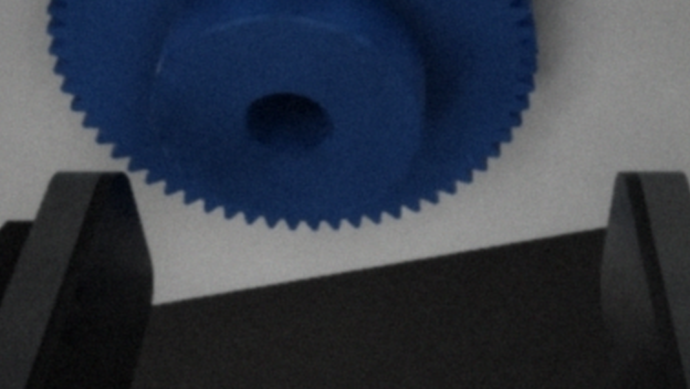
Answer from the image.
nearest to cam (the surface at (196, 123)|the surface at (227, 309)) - The surface at (196, 123).
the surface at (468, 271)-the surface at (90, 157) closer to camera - The surface at (90, 157).
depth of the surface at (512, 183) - 6.5 inches.
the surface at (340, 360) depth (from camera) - 8.4 inches.
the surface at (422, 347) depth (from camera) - 8.2 inches.
